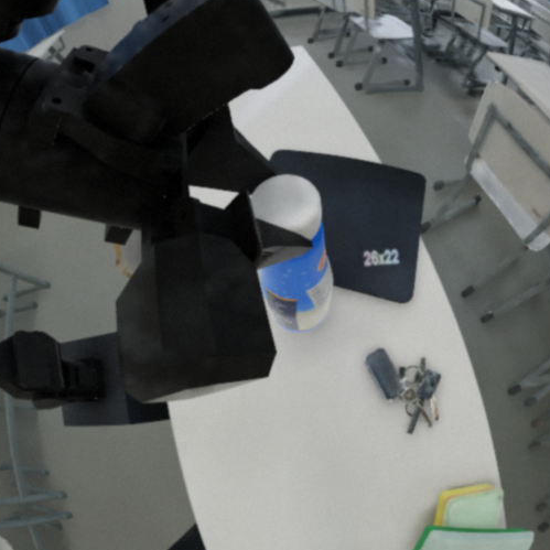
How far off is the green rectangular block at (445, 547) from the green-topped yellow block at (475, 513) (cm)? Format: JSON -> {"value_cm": 6.6}
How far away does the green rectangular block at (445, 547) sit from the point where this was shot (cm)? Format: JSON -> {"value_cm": 17.9}
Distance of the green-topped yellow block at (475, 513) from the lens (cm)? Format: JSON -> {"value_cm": 21.2}
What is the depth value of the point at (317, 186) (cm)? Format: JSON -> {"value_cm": 44.3}
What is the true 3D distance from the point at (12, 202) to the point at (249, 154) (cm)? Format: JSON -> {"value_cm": 11.9}
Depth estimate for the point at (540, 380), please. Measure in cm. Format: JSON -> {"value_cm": 78.0}
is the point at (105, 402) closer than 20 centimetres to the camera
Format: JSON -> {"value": false}
